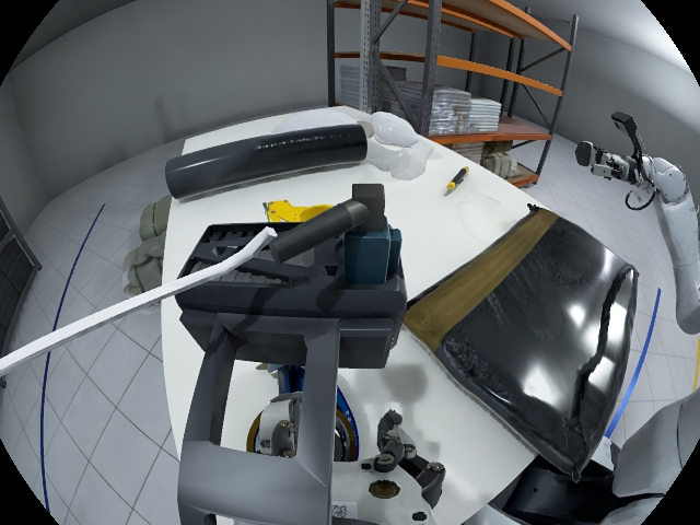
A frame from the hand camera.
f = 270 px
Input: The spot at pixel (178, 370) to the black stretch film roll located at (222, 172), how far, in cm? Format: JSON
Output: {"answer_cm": 44.9}
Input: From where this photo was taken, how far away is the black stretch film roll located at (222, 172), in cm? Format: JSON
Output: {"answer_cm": 55.2}
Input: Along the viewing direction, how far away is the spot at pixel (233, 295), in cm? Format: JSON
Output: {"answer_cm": 6.5}
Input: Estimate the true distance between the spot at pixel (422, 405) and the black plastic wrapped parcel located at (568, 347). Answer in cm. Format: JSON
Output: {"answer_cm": 18.8}
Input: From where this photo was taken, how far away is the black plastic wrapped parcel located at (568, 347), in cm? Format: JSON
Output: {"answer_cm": 23.4}
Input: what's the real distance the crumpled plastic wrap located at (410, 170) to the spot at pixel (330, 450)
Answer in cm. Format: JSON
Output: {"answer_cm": 63.8}
